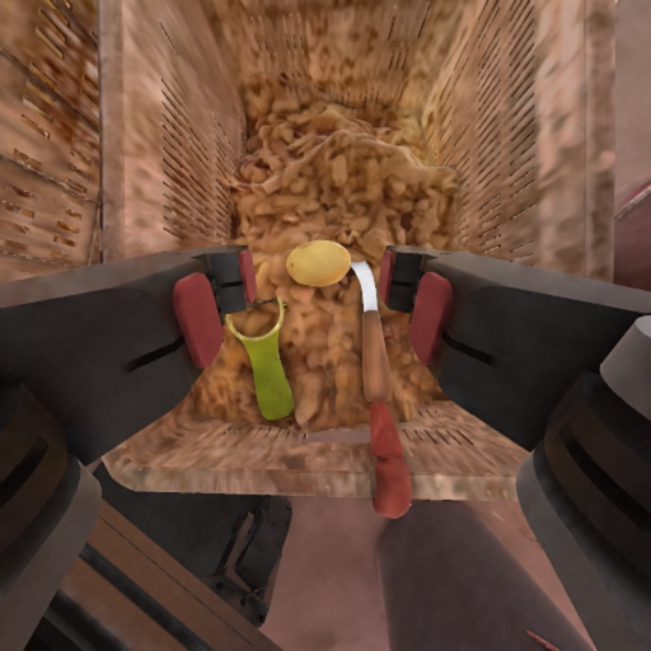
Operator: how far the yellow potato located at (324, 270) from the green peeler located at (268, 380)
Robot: 12.2 cm.
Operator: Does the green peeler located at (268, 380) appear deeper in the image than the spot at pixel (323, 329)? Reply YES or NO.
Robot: NO.
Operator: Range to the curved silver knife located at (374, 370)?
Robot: 19.5 cm.
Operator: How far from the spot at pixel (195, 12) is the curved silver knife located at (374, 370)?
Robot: 45.0 cm.
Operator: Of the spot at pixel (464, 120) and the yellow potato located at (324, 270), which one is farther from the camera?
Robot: The spot at pixel (464, 120).
